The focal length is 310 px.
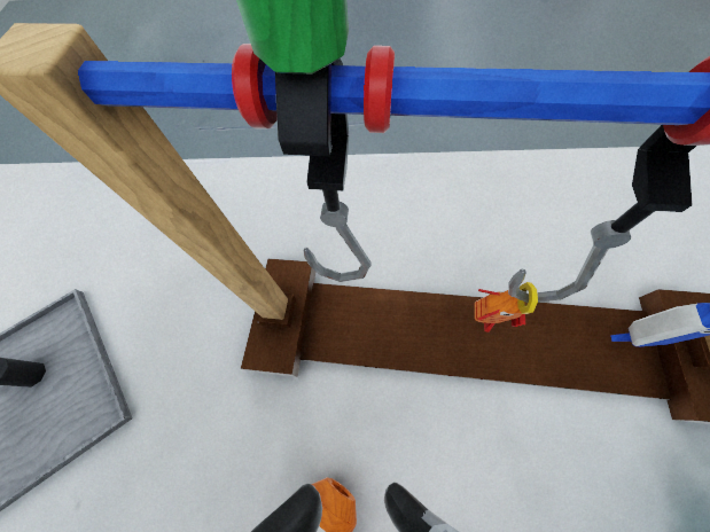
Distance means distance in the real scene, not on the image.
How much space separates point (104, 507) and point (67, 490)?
0.03m

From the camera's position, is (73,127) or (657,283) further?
(657,283)

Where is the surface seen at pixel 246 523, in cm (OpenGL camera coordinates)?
(-6.7, -15.8, -18.9)

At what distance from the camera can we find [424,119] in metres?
1.34

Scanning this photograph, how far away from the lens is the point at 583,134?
49.60 inches

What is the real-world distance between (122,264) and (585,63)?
1948 millimetres

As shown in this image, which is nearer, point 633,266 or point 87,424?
point 87,424

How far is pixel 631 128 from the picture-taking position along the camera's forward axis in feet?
4.13

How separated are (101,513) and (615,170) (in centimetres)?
47.7

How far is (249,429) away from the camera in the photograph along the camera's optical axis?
211 millimetres

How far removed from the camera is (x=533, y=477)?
0.629 feet

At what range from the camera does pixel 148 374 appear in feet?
0.76

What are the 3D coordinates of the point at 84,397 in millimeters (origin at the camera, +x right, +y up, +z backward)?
(-195, -95, -223)

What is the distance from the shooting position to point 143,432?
214mm

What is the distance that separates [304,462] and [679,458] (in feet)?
0.77

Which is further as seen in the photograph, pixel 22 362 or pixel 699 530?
pixel 22 362

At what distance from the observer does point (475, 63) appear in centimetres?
147.7

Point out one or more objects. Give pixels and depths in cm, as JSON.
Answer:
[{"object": "sardine", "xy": [688, 325], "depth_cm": 14.9}, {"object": "prawn", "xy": [491, 314], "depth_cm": 16.1}, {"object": "rack", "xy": [361, 329], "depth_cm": 23.2}]
